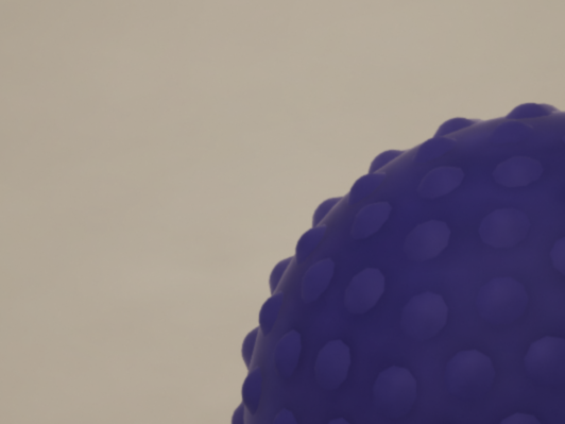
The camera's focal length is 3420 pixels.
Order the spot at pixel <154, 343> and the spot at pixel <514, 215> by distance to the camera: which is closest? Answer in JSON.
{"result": "spot at pixel <514, 215>"}
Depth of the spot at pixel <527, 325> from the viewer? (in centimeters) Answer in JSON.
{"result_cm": 41.6}
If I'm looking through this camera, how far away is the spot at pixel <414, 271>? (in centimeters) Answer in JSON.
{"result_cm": 42.5}
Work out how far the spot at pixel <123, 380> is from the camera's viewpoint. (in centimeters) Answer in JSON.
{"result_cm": 67.6}
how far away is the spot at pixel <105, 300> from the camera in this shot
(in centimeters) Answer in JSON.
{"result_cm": 71.0}
